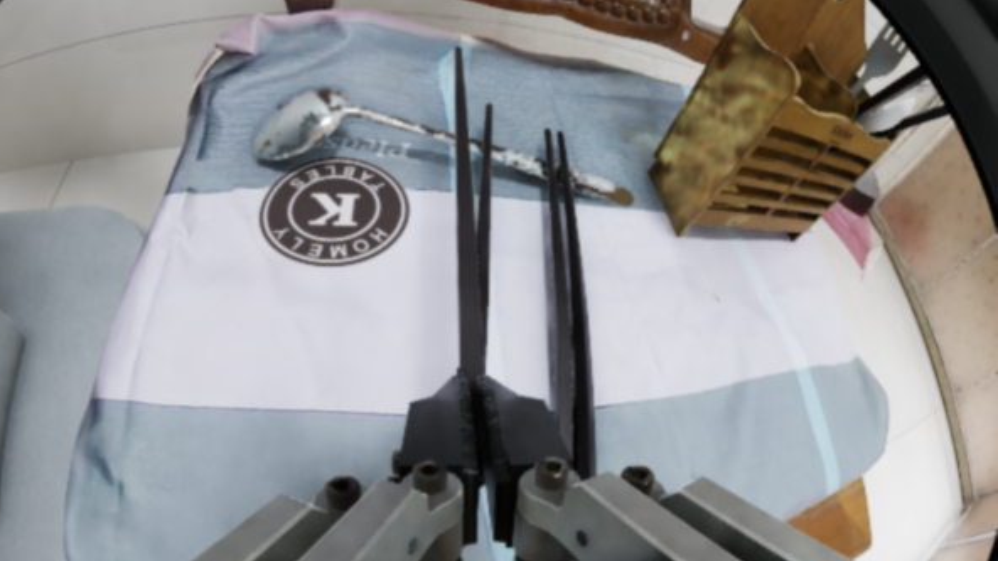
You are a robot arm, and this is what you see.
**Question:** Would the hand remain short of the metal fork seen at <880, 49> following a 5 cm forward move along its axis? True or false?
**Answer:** true

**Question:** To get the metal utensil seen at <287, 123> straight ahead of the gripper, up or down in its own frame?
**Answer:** up

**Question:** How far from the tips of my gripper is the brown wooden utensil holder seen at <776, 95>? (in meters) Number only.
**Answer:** 0.210

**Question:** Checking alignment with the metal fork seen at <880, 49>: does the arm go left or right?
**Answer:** right

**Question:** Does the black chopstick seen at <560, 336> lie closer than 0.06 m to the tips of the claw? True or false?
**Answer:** false

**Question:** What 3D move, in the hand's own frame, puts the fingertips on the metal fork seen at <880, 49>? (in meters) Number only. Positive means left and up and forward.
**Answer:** [-0.302, 0.189, 0.079]

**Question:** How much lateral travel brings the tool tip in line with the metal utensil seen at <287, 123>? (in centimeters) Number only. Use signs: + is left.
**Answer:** 9.9

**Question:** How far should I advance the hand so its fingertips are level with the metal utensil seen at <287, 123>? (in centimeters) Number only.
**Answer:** 12.2

